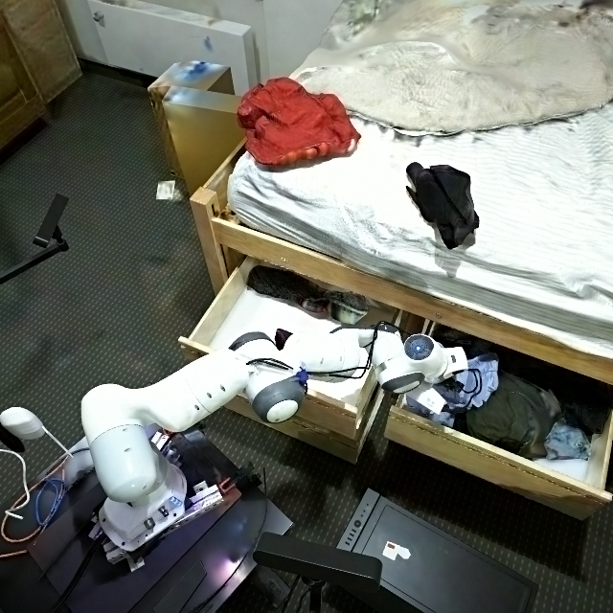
Depth estimate for the red shirt located at <270, 107>, please. In meters, please.
=> 1.53 m.
Under 3 m from the camera, the black cloth located at <441, 206>? (yes/no)
=> Yes.
Report the depth value at the drawer located at <543, 482>. In meters, please.
=> 1.49 m.
